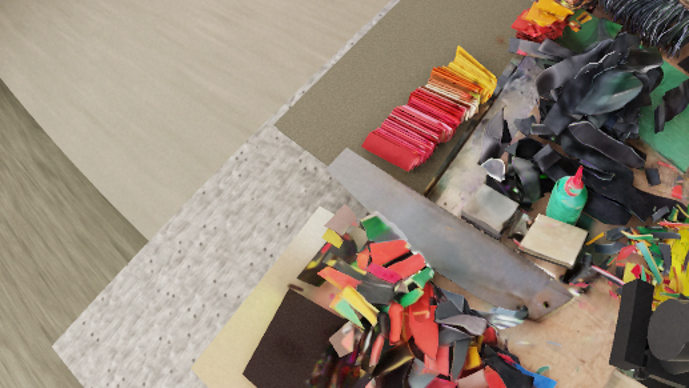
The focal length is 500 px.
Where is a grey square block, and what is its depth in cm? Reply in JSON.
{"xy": [493, 206], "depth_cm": 72.6}
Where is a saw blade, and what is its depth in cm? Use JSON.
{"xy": [413, 215], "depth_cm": 74.6}
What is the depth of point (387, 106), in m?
0.922
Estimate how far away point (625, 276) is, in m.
0.648
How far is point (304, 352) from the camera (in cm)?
64.7
